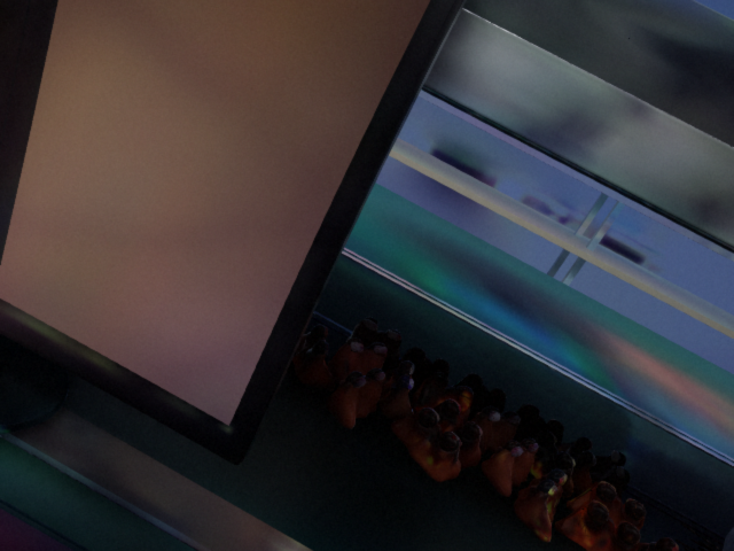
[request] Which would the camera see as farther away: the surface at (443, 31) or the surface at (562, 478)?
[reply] That's the surface at (562, 478).
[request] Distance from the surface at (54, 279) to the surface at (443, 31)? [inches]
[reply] Approximately 8.7 inches.
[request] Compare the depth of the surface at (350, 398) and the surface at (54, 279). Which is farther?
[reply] The surface at (350, 398) is further.
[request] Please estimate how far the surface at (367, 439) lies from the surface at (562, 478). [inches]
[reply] Around 8.0 inches, point to point.
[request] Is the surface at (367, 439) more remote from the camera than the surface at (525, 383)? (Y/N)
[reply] N
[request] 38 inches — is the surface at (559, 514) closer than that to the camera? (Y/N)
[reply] Y
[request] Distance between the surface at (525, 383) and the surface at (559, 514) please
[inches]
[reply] 10.8 inches
